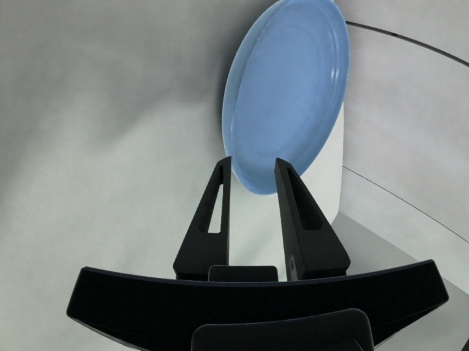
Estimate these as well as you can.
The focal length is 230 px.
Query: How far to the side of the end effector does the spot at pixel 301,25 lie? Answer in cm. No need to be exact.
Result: Laterally, the spot at pixel 301,25 lies away from the gripper tips by 5 cm to the right.
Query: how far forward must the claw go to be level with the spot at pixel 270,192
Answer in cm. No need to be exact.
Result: The approach depth from the fingertips to the spot at pixel 270,192 is about 6 cm.
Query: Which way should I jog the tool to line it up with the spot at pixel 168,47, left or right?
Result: To bring the tool in line with the spot at pixel 168,47, nudge it left.
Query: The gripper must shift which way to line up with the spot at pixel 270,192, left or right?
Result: Measured against the claw, the spot at pixel 270,192 lies right.
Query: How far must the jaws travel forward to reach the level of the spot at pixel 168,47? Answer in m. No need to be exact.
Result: In the pointing direction, the distance still to close between the jaws and the spot at pixel 168,47 is 0.03 m.
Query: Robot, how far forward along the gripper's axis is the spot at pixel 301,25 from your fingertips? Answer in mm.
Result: The gripper's remaining advance to be level with the spot at pixel 301,25 is 120 mm.
